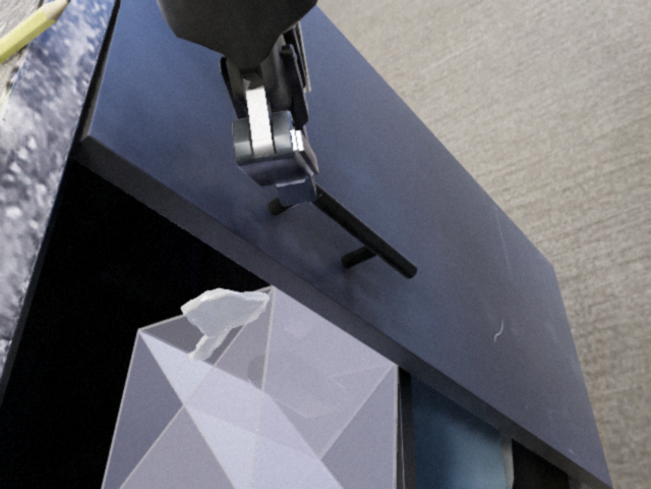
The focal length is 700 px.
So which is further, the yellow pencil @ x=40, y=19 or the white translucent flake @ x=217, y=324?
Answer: the white translucent flake
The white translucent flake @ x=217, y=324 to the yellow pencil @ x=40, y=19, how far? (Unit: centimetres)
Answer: roughly 25.1cm
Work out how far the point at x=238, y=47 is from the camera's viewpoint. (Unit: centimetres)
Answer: roughly 29.2cm
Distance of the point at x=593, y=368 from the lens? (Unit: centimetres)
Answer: roughly 97.9cm
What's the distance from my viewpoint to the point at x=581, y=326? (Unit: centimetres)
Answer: roughly 101.9cm
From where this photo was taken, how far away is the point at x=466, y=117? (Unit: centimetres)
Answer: roughly 136.9cm
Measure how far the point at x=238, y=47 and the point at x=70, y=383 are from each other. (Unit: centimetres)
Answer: roughly 71.4cm
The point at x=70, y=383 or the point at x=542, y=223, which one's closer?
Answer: the point at x=70, y=383
